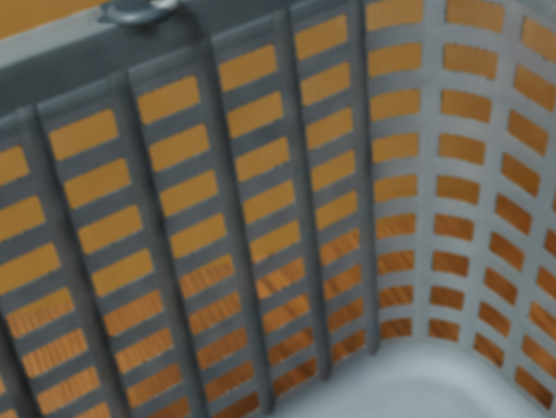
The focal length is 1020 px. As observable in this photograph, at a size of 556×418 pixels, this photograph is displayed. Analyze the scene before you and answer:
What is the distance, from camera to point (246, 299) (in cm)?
47.6

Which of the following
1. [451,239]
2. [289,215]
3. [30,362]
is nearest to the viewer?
[289,215]

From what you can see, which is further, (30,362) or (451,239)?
(30,362)

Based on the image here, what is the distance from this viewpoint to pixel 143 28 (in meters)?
0.381

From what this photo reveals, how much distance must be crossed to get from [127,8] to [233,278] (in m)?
0.139

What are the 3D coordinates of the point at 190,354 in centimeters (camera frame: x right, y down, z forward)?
(-4.0, 6.7, 47.2)

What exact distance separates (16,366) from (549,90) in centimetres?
39.1

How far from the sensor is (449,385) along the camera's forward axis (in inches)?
21.46

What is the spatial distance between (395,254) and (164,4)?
0.326 metres

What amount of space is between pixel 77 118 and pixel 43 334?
0.095 m

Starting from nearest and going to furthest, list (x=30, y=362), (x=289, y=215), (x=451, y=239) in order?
(x=289, y=215) < (x=451, y=239) < (x=30, y=362)

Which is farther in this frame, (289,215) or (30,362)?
(30,362)

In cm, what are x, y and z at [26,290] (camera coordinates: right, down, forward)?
(-9.7, 3.1, 40.6)

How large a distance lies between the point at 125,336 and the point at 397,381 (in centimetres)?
17.1

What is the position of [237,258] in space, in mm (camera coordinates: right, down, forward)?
(-18, 22, 460)

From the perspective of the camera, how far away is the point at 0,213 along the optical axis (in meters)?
0.599

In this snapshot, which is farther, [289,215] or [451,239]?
[451,239]

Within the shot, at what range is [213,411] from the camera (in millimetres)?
501

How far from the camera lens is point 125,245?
42.3cm

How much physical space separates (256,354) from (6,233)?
192 mm

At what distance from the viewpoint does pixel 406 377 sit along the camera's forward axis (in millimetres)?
552

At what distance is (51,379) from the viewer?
1.425ft

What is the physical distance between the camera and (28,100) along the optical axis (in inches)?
14.53
